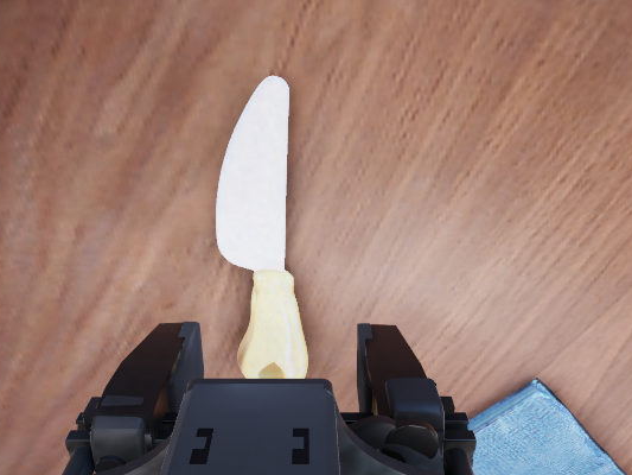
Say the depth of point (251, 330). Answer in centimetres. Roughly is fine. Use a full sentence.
Point (251, 330) appears at a camera distance of 21 cm.
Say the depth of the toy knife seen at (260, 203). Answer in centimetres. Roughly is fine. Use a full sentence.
The toy knife seen at (260, 203) appears at a camera distance of 19 cm.
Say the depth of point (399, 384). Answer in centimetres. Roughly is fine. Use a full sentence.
Point (399, 384) appears at a camera distance of 13 cm.
